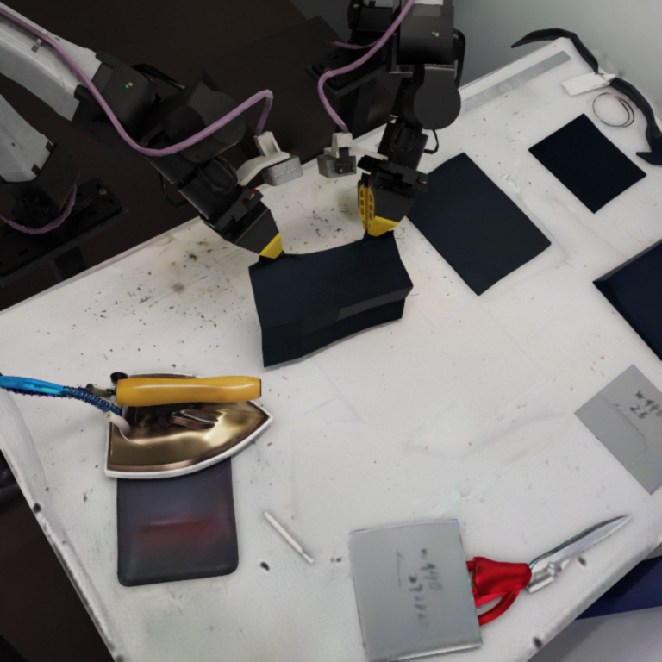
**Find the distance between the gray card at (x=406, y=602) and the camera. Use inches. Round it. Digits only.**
33

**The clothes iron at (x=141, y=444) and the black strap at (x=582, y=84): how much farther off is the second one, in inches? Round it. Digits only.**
17

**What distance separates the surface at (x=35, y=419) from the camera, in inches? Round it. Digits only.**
36

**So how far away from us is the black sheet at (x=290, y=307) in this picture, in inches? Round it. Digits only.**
35

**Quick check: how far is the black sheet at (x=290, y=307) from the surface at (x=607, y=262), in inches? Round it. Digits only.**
21

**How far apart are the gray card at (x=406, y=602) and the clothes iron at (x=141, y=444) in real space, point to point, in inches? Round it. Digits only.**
15

